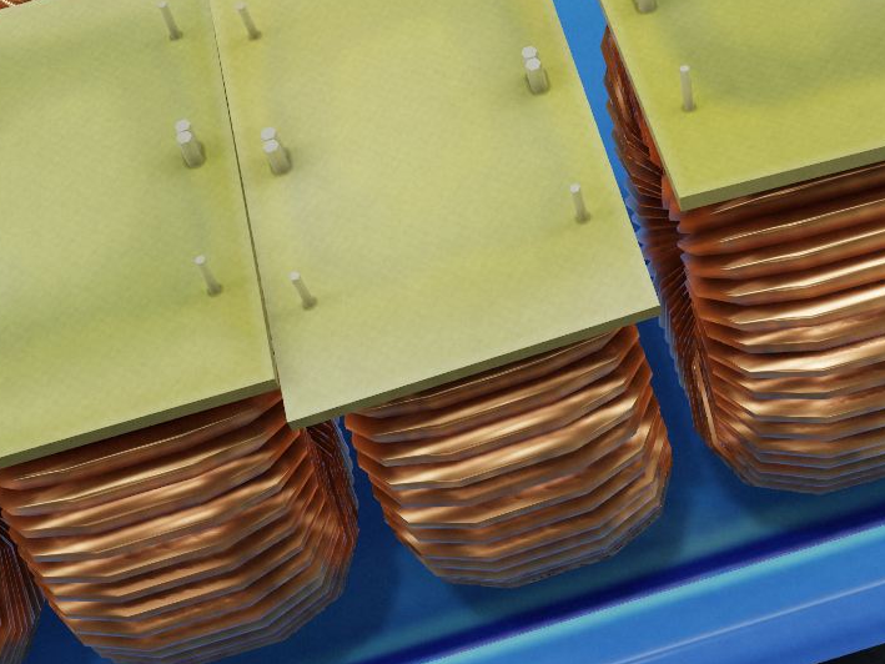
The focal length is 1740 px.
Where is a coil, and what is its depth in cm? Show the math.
Location: (418, 224)
Edges: (266, 308), (621, 198)
Apparent span = √((621 − 266)² + (308 − 198)²) = 372 px
Actual span ≈ 3.0 cm
Distance = focal length × actual span / apparent span = 1740 × 3.0 / 372 = 14.0 cm
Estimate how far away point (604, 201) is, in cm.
14.1
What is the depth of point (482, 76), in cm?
15.0
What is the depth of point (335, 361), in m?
0.136
